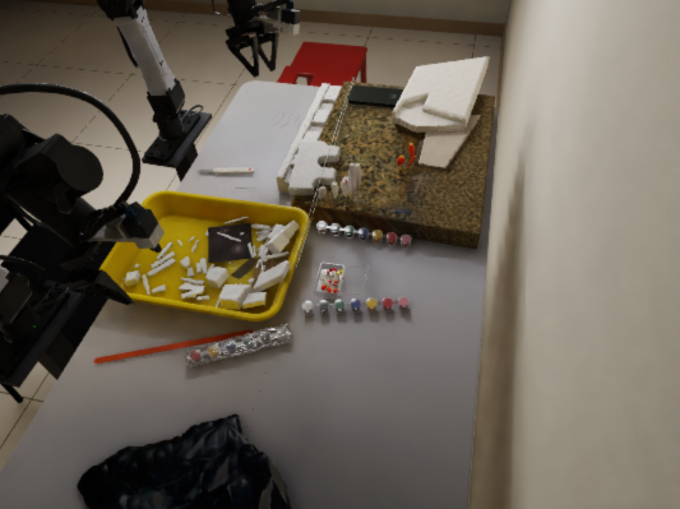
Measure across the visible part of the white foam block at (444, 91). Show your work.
Actual span ~ 18.8 cm
Edge pixels: (409, 78), (474, 102)
Span in pixels = sqrt((474 - 409)**2 + (102 - 78)**2) = 69 px
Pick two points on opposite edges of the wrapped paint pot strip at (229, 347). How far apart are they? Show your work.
Actual span ~ 20.6 cm
Edge pixels: (184, 359), (293, 331)
Span in pixels = sqrt((293 - 184)**2 + (359 - 331)**2) = 113 px
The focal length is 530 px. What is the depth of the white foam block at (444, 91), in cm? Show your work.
Distance = focal length * actual span / span in pixels = 530 * 18.8 / 69 = 144.4 cm
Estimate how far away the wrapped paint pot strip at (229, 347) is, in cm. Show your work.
Distance = focal length * actual span / span in pixels = 530 * 20.6 / 113 = 96.6 cm
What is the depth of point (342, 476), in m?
0.847
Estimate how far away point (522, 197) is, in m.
1.359
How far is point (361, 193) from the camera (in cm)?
119.3
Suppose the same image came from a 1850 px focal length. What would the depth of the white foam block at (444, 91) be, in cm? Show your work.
Distance = focal length * actual span / span in pixels = 1850 * 18.8 / 69 = 504.1 cm
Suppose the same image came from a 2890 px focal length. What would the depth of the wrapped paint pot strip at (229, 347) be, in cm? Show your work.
Distance = focal length * actual span / span in pixels = 2890 * 20.6 / 113 = 526.8 cm
